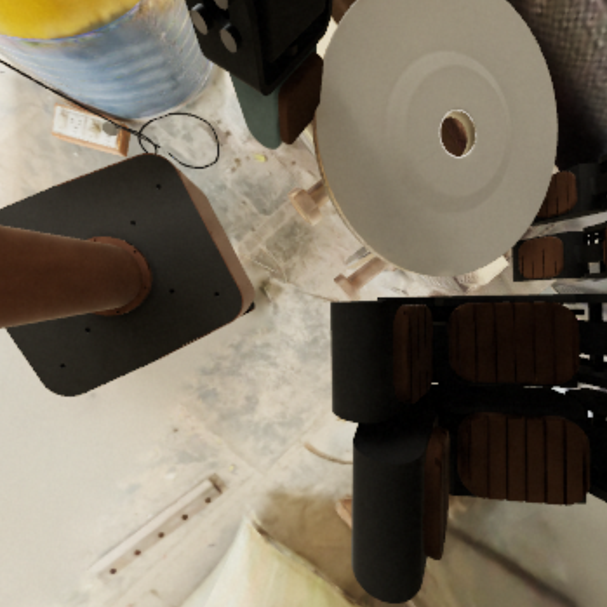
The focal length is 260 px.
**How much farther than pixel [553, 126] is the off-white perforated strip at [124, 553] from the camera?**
The difference in camera distance, the off-white perforated strip at [124, 553] minus pixel [553, 126], is 98.8cm.

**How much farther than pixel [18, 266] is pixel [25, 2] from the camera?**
The difference in camera distance, pixel [25, 2] minus pixel [18, 266], is 13.8cm.

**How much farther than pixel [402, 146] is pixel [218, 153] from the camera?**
The difference in camera distance, pixel [218, 153] minus pixel [402, 146], is 84.0cm.

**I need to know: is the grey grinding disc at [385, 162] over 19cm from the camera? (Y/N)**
N.

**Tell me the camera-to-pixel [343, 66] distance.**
Measured from the camera, pixel [343, 66] is 8.1cm away.

